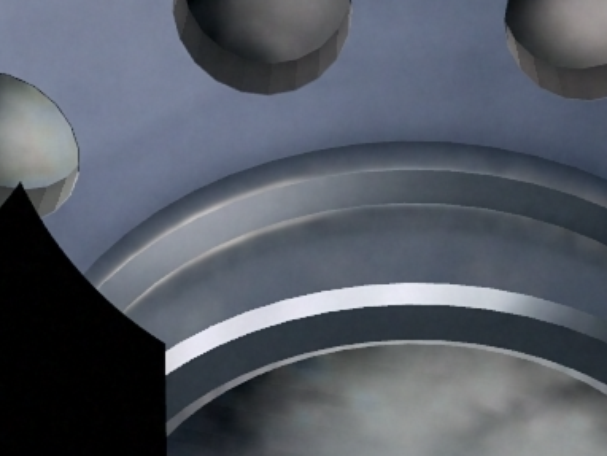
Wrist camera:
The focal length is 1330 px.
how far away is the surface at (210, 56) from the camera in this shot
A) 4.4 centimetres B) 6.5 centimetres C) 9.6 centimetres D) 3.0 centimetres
C) 9.6 centimetres
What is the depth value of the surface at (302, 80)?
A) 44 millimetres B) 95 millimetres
B) 95 millimetres
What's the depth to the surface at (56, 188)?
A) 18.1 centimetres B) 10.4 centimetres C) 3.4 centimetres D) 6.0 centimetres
B) 10.4 centimetres
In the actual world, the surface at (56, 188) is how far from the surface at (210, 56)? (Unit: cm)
1.7 centimetres
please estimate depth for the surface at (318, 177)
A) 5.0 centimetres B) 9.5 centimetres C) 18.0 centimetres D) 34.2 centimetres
B) 9.5 centimetres
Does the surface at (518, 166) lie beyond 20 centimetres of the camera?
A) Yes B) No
B) No
